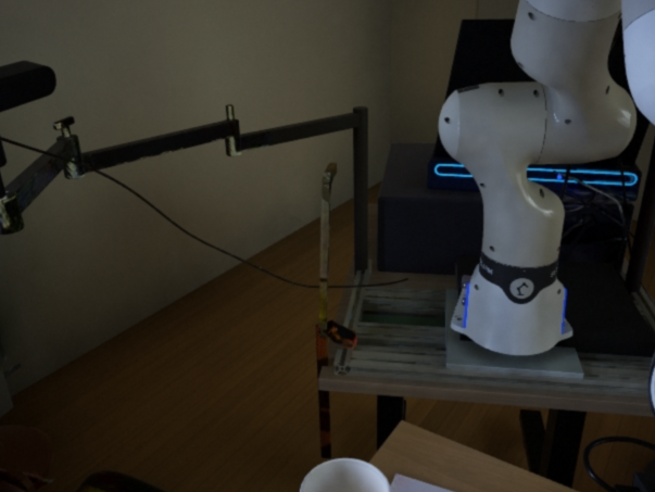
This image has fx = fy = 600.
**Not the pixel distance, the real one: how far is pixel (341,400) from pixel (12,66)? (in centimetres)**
approximately 164.3 centimeters

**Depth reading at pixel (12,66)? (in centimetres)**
approximately 57.5 centimeters

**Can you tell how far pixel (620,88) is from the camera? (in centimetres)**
approximately 76.6 centimeters

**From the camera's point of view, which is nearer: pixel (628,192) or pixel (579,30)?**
pixel (579,30)

